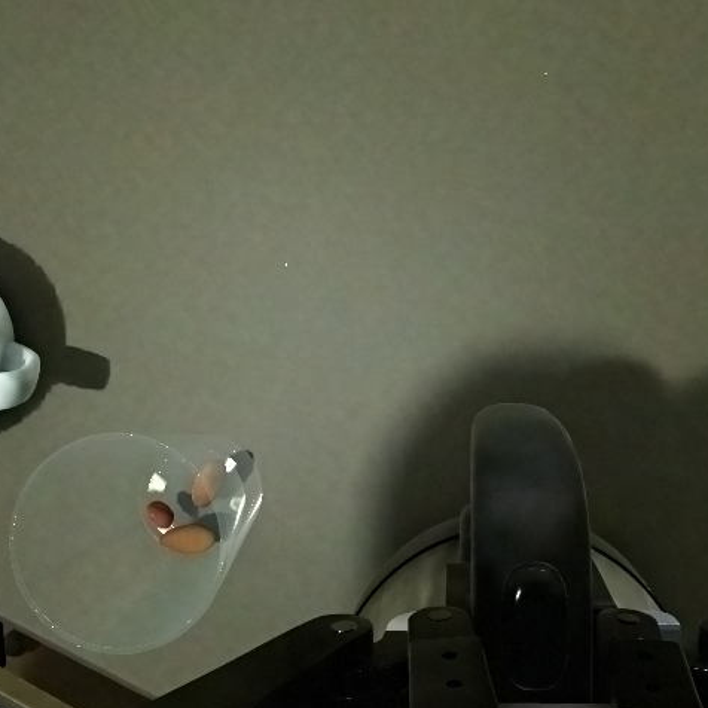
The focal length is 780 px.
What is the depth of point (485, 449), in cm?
17.0
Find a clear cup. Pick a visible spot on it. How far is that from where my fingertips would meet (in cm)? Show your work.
Where the fingertips would meet: at (518, 601), depth ~ 19.7 cm
Clear cup: at (60, 571), depth ~ 28.3 cm
Ahead = object depth - fingertip depth = 28.3 - 19.7 = 8.6 cm
Right of the fingertips ~ -16.0 cm
Down from the fingertips ~ 2.0 cm
Distance = sqrt(ahead**2 + right**2 + down**2) = sqrt(8.6**2 + (-16.0)**2 + 2.0**2) = 18.3 cm
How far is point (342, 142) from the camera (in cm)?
34.6
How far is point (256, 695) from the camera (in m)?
0.12
